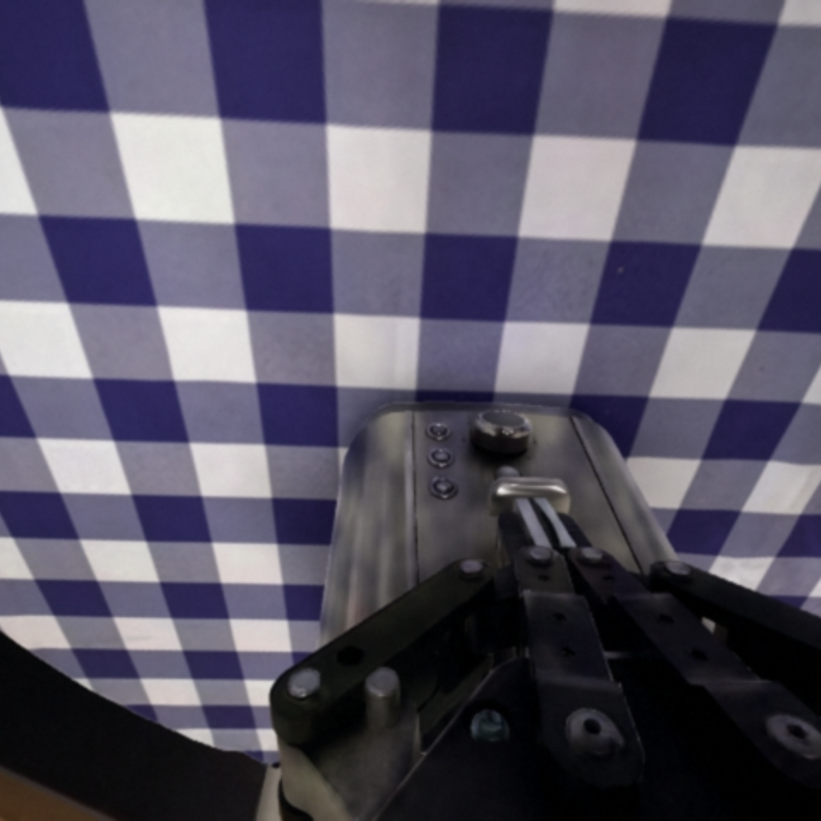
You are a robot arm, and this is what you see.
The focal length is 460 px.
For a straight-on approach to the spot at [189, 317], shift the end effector 15.6 cm left and 7.0 cm up.
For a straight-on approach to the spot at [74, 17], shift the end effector 16.9 cm left and 18.0 cm up.
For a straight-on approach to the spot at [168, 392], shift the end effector 17.8 cm left and 3.0 cm up.
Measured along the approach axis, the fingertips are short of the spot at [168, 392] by 8.7 cm.
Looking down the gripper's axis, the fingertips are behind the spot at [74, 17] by 4.1 cm.
